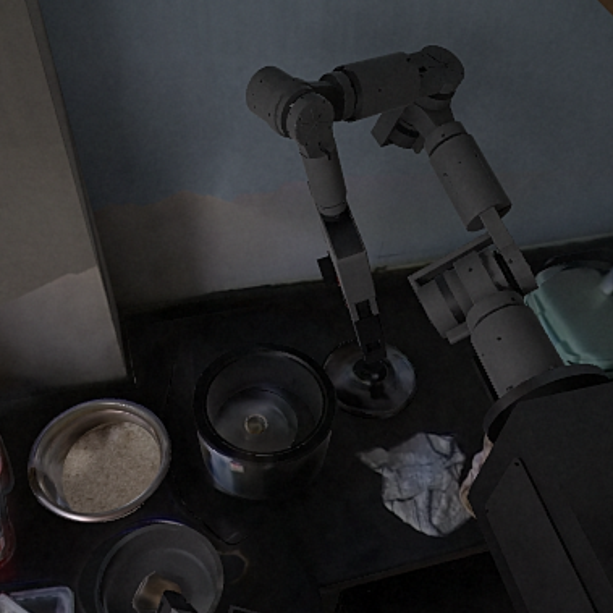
distance camera to the dish cloth at (432, 484):
1.2 m.
distant one of the black pot at (266, 408), the spot at (445, 293):
The black pot at (266, 408).
depth reading for the spot at (298, 374):
1.2 m.
the spot at (156, 424) depth estimate:
1.2 m.
